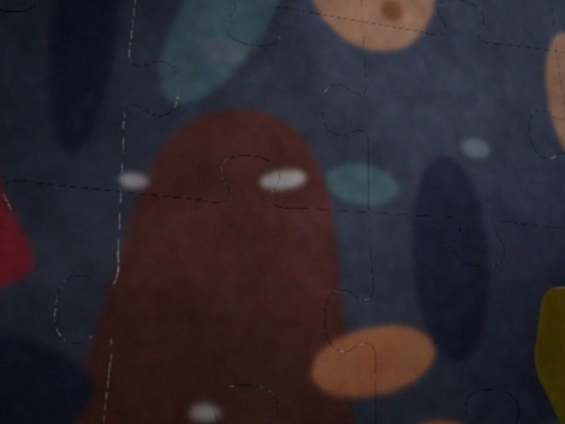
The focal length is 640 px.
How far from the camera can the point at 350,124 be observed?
0.463 feet

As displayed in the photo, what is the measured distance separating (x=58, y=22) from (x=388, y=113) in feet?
0.241

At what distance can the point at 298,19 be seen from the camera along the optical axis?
5.69 inches

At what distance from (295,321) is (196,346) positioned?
0.020 metres

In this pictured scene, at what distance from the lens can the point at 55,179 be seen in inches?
4.74

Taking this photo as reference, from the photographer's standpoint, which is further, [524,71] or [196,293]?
[524,71]

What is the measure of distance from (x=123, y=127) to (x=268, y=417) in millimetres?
63

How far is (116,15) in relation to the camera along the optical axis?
0.133 meters

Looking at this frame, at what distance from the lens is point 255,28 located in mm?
141

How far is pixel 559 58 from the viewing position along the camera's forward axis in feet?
0.533

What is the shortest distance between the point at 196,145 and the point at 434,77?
6.0 centimetres

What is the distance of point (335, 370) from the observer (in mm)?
126

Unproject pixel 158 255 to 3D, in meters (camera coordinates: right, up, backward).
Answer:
(-0.024, -0.008, -0.122)

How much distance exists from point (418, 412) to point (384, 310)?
0.021 meters

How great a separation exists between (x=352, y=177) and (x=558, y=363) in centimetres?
5.7

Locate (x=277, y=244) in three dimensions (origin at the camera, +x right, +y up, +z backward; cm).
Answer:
(-0.1, -0.7, -12.9)

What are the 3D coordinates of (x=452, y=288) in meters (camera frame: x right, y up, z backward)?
(0.036, -0.016, -0.138)

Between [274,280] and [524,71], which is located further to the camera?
[524,71]

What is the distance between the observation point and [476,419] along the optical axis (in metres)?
0.132

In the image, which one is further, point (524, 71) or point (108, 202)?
point (524, 71)

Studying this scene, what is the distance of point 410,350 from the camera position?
0.431 feet
